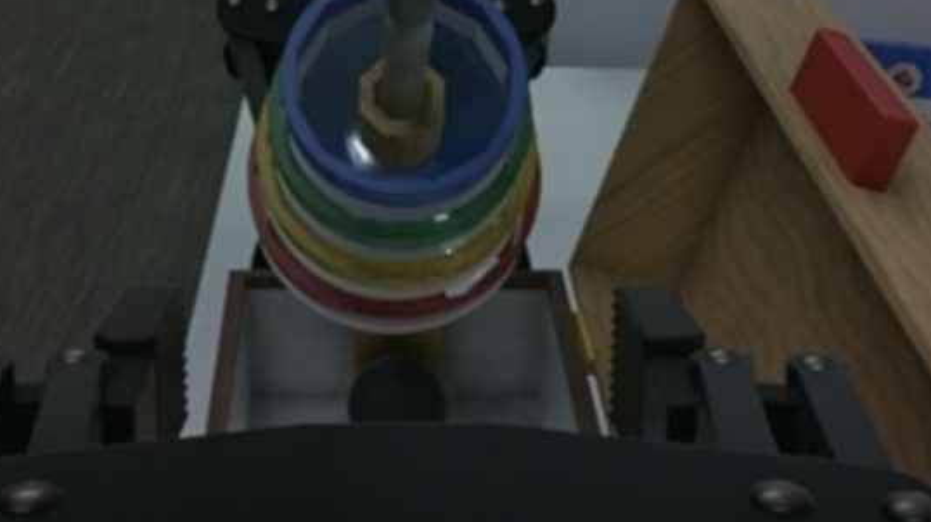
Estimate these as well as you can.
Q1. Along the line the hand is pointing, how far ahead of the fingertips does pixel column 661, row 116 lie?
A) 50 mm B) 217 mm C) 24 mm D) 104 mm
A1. B) 217 mm

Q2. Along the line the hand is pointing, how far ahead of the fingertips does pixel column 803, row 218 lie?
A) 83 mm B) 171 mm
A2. B) 171 mm

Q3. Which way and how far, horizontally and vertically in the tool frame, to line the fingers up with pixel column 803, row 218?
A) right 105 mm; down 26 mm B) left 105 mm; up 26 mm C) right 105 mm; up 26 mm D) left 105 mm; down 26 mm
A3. A) right 105 mm; down 26 mm

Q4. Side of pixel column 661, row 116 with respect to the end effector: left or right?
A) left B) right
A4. B) right

